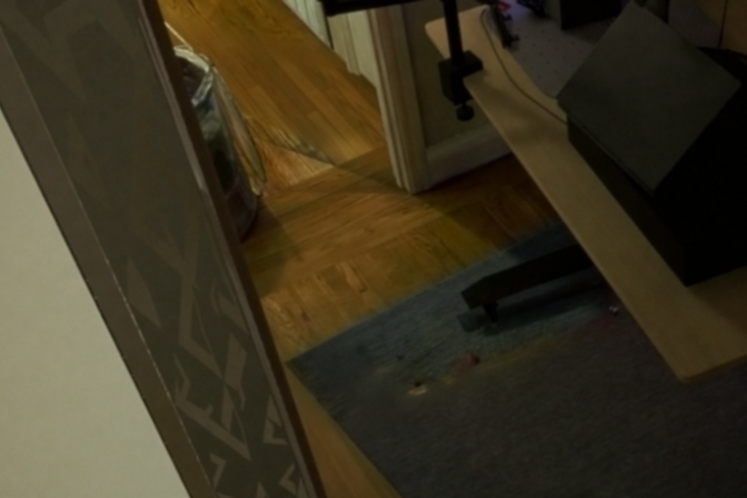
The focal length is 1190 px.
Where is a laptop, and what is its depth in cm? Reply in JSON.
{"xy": [688, 134], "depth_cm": 201.9}
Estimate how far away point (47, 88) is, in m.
0.968
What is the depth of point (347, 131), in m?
3.877
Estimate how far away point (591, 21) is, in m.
2.593
